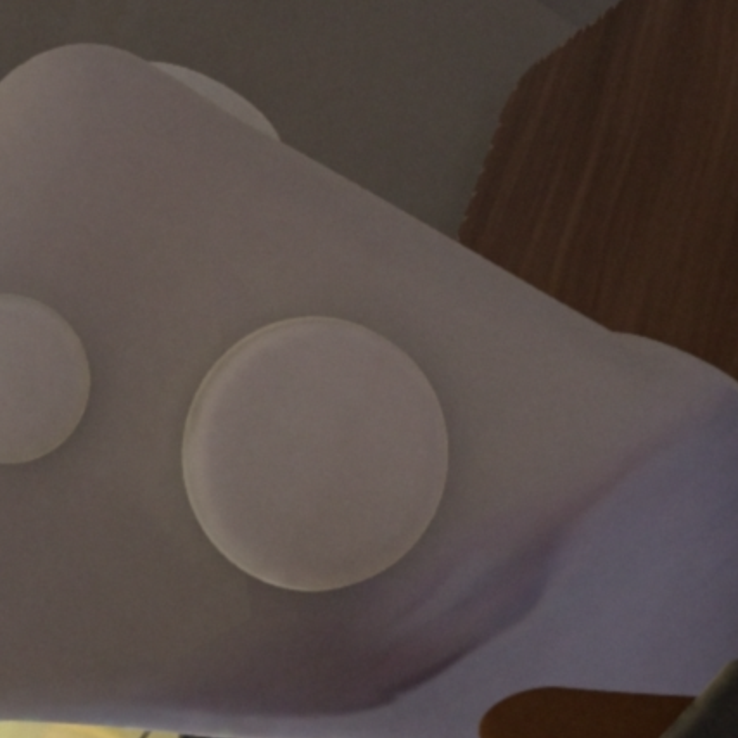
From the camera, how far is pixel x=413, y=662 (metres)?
0.202 m

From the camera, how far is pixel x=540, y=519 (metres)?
0.219 m

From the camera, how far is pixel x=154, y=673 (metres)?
0.178 m

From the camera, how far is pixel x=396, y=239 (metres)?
0.210 m

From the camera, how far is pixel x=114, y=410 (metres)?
0.179 m

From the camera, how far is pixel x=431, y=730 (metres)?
0.204 m

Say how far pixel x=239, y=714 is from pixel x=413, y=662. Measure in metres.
0.045 m

